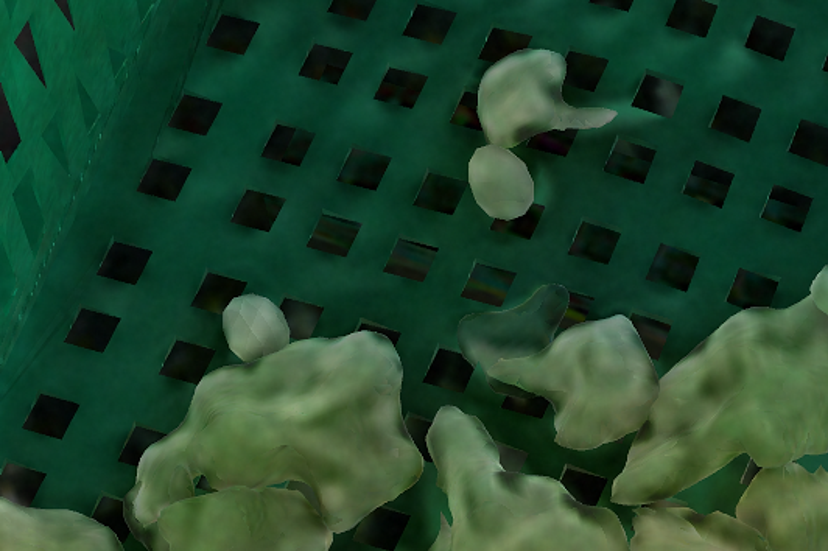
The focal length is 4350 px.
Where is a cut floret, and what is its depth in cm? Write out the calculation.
Location: (313, 421)
Edge pixels: (183, 422), (328, 548)
Size in pixels = √((328 − 183)² + (548 − 422)²) = 192 px
Real size ≈ 4.6 cm
Depth = focal length × real size ÷ size in pixels = 4350 × 4.6 ÷ 192 = 104.2 cm
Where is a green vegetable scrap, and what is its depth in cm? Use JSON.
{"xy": [775, 414], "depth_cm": 95.5}
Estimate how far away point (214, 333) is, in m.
1.022
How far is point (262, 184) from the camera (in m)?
1.039
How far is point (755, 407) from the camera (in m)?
0.958
